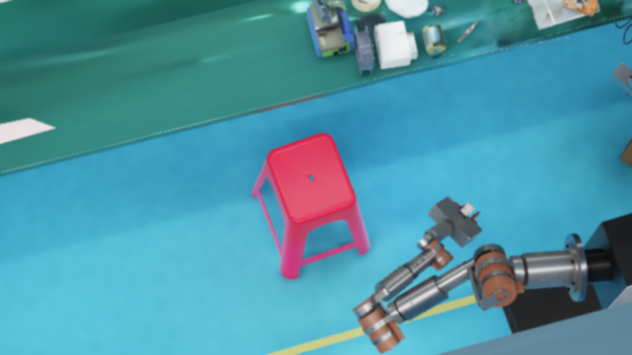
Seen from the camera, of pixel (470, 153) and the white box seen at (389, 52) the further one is pixel (470, 153).
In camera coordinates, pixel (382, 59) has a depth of 4.17 m.
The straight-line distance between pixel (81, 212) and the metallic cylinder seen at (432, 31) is 1.44 m.
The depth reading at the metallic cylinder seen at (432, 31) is 4.20 m.
